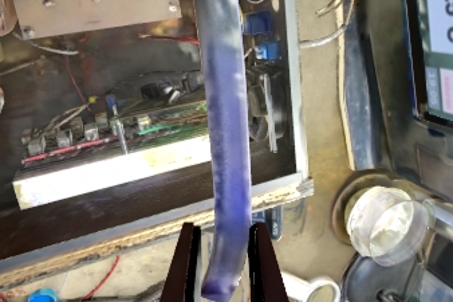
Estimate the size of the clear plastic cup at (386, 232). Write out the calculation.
True span ≈ 10.0 cm
Edge pixels: (368, 251), (417, 202)
Apparent span = √((417 − 368)² + (251 − 202)²) = 69 px
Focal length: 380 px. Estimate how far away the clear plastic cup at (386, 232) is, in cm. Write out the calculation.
Depth = focal length × true span / apparent span = 380 × 10.0 / 69 = 55.1 cm
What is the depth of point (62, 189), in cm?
31.0
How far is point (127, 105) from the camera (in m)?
0.344
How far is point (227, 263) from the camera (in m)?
0.156
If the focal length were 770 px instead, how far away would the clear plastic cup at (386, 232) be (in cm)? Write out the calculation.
Depth = focal length × true span / apparent span = 770 × 10.0 / 69 = 111.6 cm
